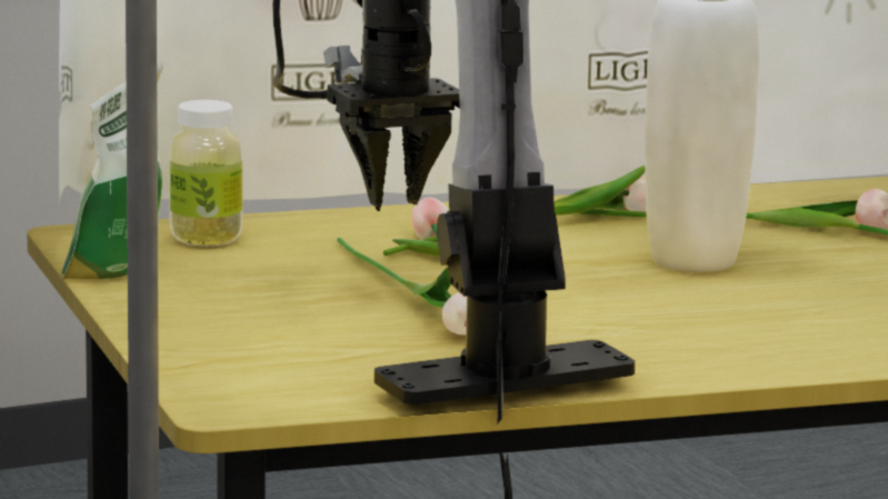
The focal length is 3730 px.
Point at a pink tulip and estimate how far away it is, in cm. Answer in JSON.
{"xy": [456, 307], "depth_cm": 303.2}
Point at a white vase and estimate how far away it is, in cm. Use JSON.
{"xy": [708, 198], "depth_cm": 321.9}
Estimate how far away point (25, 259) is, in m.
4.890
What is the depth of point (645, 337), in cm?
306.2
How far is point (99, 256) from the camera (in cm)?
317.2
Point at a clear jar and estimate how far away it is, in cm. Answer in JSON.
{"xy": [199, 175], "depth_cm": 326.1}
